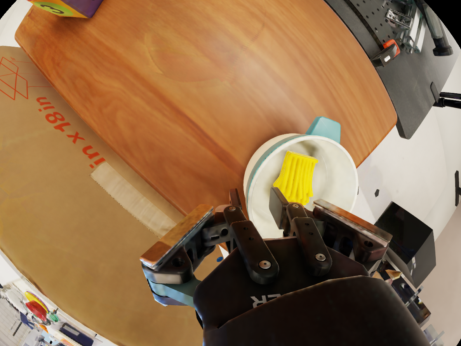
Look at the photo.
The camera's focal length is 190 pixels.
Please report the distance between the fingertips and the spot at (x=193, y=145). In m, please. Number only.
0.092
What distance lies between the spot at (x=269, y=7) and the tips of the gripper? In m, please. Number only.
0.224
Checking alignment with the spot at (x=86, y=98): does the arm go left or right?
left
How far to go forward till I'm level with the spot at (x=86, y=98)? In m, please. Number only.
0.059
